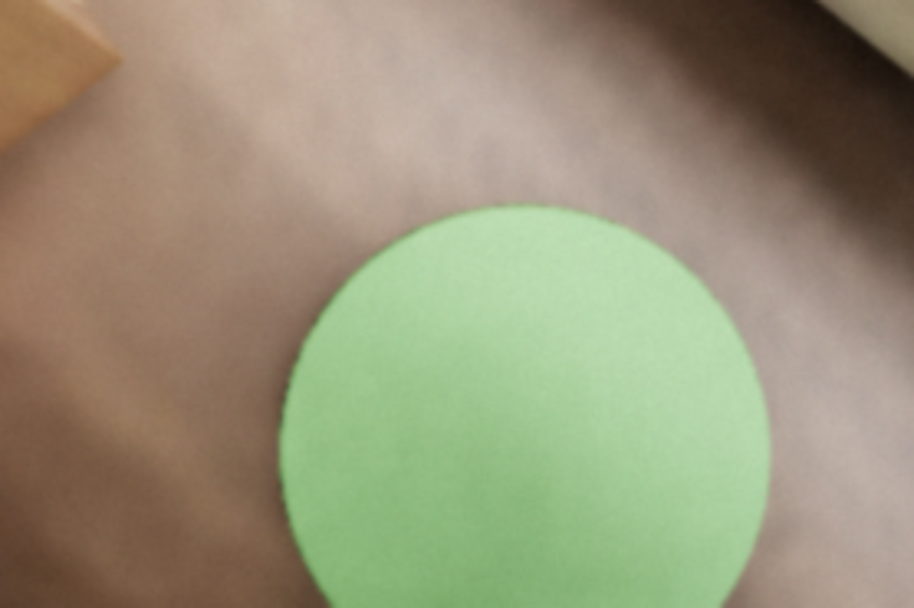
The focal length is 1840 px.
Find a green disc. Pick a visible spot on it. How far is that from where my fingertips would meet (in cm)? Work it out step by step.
Where the fingertips would meet: pixel (526, 470), depth ≈ 9.7 cm
Green disc: pixel (613, 481), depth ≈ 16.2 cm
Forward = object depth - fingertip depth = 16.2 - 9.7 = 6.5 cm
Right of the fingertips ≈ 1.3 cm
Down from the fingertips ≈ 1.5 cm
Distance = √(forward² + right² + down²) = √(6.5² + 1.3² + 1.5²) = 6.8 cm
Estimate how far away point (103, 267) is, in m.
0.167
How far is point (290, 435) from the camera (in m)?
0.162
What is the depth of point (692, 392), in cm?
16.2
